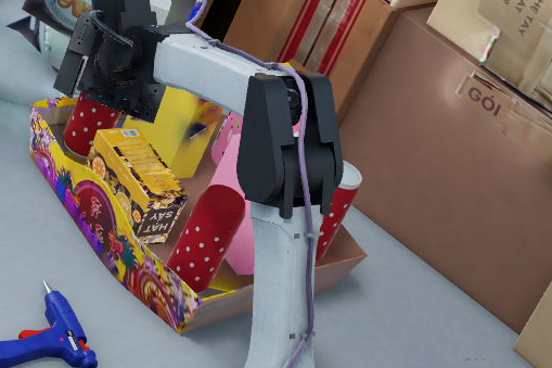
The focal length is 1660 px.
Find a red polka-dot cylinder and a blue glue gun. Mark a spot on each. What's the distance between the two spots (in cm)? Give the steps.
Red polka-dot cylinder: at (203, 248), depth ≈ 192.4 cm
Blue glue gun: at (66, 333), depth ≈ 186.1 cm
Gap in the image plane ≈ 18.0 cm
Depth gap = 192.4 - 186.1 = 6.3 cm
Distance = √(gap in the image plane² + depth gap²) = √(18.0² + 6.3²) = 19.1 cm
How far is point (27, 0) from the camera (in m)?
2.426
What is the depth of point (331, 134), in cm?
169.3
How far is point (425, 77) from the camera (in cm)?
219.2
